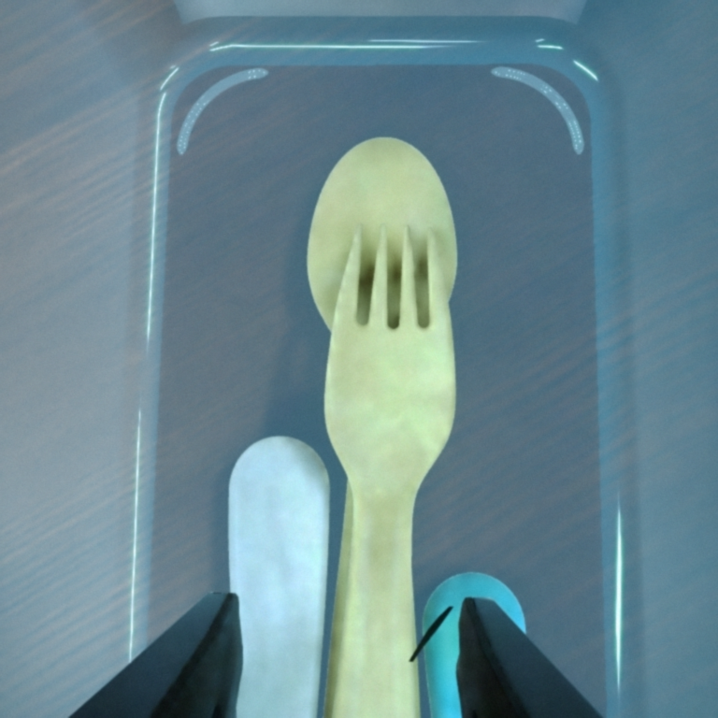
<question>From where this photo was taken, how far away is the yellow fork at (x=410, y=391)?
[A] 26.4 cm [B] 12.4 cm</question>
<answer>B</answer>
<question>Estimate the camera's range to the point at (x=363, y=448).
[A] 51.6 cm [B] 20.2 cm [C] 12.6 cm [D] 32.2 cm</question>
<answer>C</answer>
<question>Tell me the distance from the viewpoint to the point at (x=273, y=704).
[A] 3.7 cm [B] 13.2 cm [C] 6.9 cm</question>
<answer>B</answer>
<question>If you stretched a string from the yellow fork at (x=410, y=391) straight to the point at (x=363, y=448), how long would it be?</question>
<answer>1.5 cm</answer>
